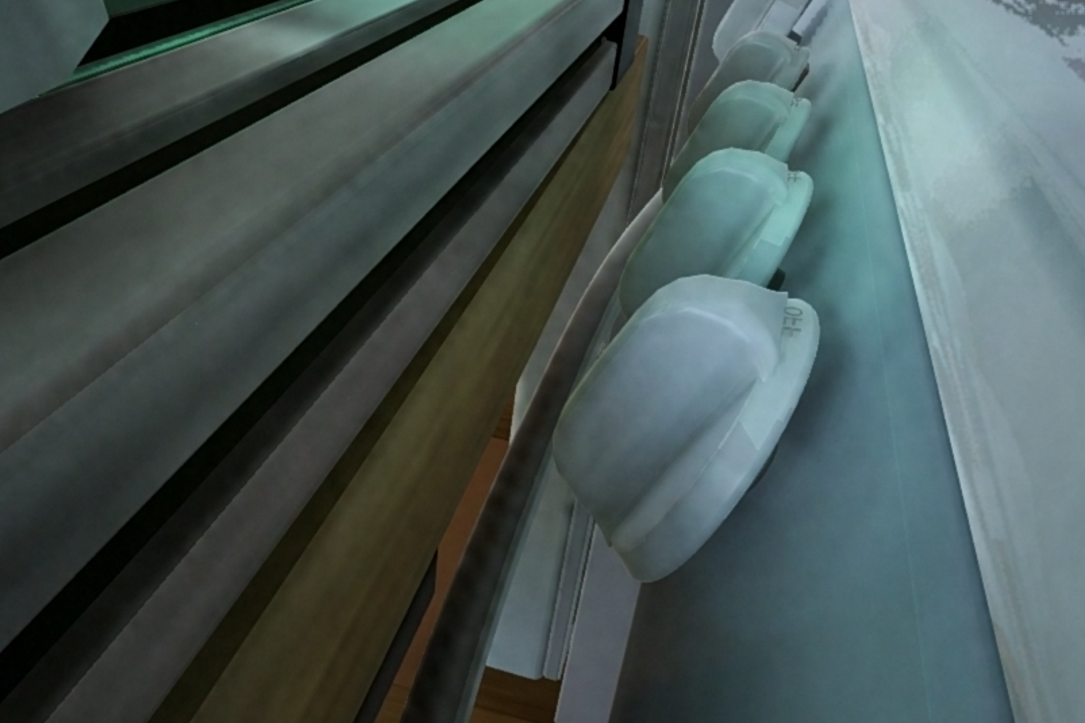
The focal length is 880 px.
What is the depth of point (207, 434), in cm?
7.4
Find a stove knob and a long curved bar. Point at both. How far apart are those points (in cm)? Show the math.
Stove knob: at (653, 411), depth ≈ 13.9 cm
Long curved bar: at (476, 596), depth ≈ 22.7 cm
Offset across the image ≈ 6.8 cm
Depth offset = 22.7 − 13.9 = 8.8 cm
Total distance = √(offset across the image² + depth offset²) = √(6.8² + 8.8²) = 11.1 cm
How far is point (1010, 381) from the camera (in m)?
0.089
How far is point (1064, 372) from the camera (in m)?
0.081
